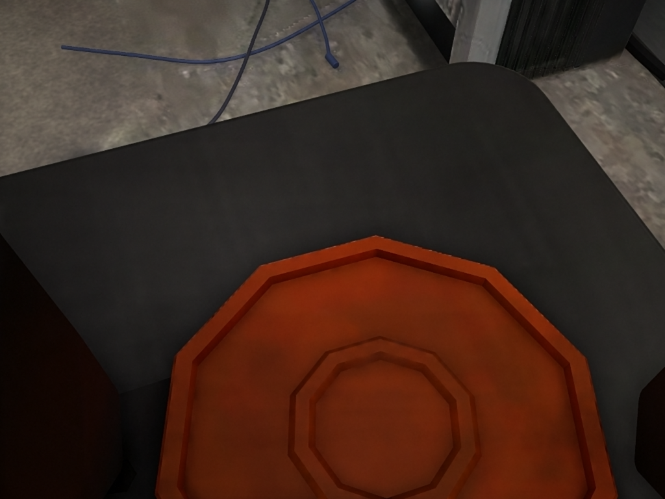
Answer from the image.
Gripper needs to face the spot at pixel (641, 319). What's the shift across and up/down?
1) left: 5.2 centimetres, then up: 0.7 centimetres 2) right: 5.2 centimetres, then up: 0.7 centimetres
2
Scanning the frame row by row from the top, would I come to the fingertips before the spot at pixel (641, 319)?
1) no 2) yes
1
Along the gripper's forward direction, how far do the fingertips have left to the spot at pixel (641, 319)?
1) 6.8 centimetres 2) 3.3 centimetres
2
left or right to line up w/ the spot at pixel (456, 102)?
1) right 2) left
1
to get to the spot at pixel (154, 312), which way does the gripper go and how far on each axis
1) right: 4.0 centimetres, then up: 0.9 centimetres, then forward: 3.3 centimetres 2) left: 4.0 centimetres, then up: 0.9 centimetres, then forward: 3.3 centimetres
2
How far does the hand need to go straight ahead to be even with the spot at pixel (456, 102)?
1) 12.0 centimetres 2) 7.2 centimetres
2
